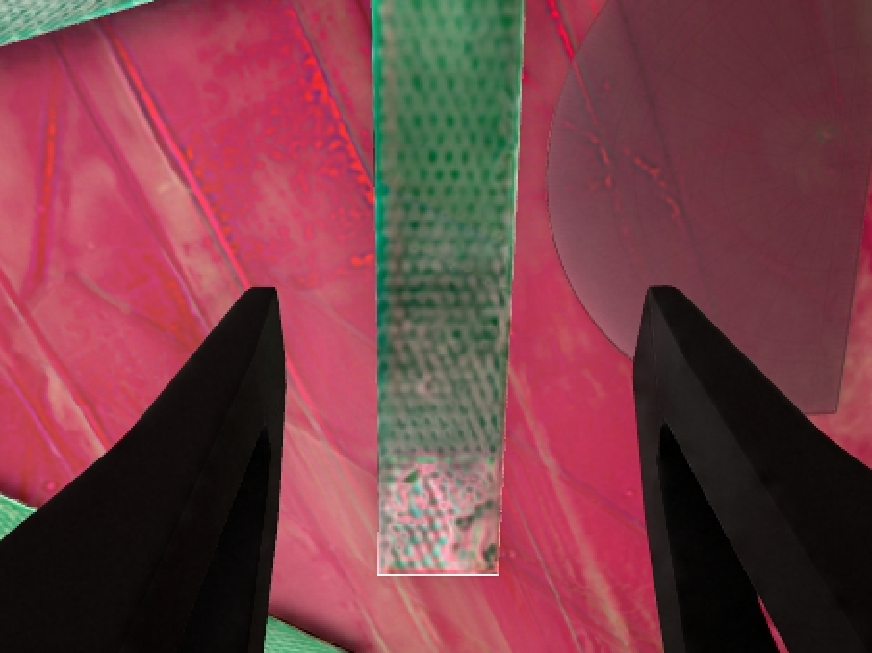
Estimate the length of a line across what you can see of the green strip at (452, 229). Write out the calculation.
True size ≈ 1.5 cm
Edges: (375, 229), (515, 229)
Size in pixels = 515 - 375 = 140 px
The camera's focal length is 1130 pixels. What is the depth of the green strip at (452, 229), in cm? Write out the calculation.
Distance from the camera = focal length · true size / size in pixels = 1130 · 1.5 / 140 = 12.1 cm
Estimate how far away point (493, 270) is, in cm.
12.2
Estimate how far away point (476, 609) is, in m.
0.236
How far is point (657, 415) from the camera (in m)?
0.116
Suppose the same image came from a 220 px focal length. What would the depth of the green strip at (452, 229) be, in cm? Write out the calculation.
Distance from the camera = focal length · true size / size in pixels = 220 · 1.5 / 140 = 2.4 cm
